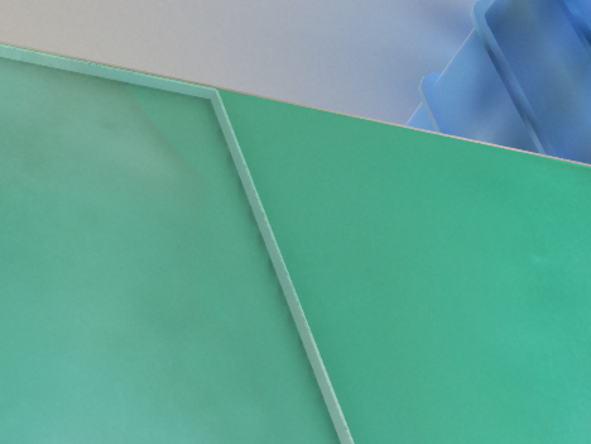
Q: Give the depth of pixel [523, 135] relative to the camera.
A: 116.0 cm.
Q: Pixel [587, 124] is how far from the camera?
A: 109.7 cm.
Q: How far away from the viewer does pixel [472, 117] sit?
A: 121.9 cm.
